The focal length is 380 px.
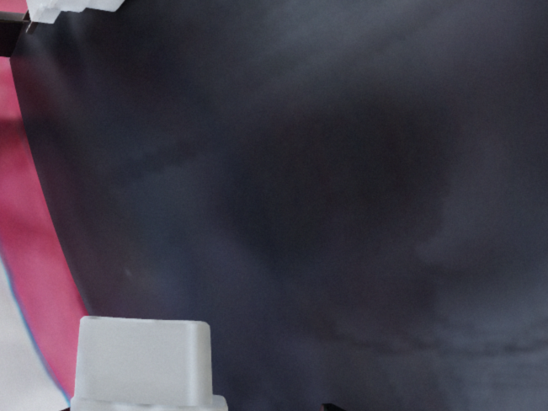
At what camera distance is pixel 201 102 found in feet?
0.587

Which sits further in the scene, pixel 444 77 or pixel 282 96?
pixel 282 96

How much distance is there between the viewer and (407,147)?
0.137 m

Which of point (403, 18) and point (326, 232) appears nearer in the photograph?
point (403, 18)

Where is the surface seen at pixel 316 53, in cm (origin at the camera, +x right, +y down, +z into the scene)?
(1.8, -6.1, 14.6)

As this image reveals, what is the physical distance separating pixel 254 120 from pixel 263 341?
11.0cm

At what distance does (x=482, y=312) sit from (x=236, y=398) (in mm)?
144

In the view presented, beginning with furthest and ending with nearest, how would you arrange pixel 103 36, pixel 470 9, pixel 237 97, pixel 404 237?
1. pixel 103 36
2. pixel 237 97
3. pixel 404 237
4. pixel 470 9

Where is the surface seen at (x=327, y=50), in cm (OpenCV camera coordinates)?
(2.3, -6.1, 14.3)

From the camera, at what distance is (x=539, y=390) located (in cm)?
12.3

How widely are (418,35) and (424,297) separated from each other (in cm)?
10.0

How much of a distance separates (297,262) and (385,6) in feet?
0.371

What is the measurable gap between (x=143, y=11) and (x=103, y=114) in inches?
2.80

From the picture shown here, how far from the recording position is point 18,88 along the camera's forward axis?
0.279 metres

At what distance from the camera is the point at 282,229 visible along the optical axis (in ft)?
0.560

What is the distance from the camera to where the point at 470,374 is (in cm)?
13.8

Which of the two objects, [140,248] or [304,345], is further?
[140,248]

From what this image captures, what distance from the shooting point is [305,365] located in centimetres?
17.8

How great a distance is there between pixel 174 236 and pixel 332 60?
125 mm

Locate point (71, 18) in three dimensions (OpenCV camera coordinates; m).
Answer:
(-0.142, -0.133, 0.222)

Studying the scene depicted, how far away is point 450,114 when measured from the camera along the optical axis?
0.126m

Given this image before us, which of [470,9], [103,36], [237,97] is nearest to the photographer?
[470,9]

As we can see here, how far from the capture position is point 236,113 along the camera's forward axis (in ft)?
0.559
